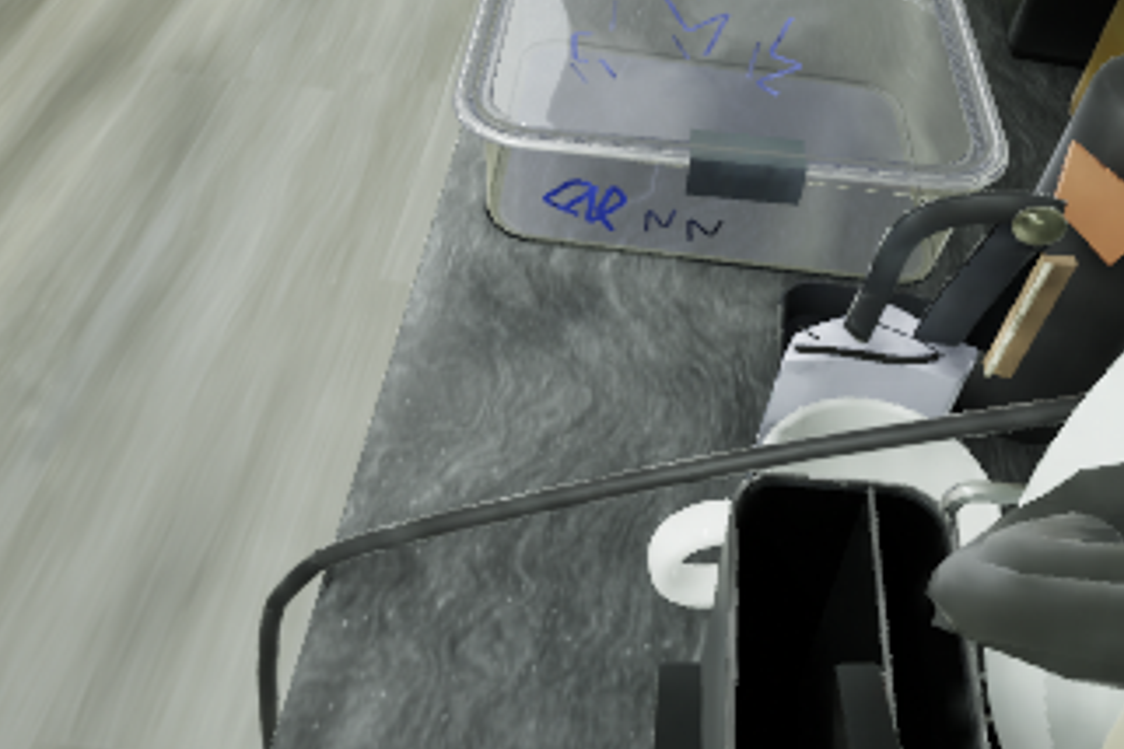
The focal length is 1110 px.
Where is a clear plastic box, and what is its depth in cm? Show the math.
Position in the image: (730, 78)
Edges: (459, 70), (1004, 134)
Size in the image = √((1004 − 459)² + (134 − 70)²) = 549 px
Physical size ≈ 26.7 cm
Distance from the camera = focal length × physical size ÷ size in the image = 1110 × 26.7 ÷ 549 = 54.0 cm
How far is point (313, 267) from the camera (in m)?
1.672
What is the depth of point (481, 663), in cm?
39.8
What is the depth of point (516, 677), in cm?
39.7
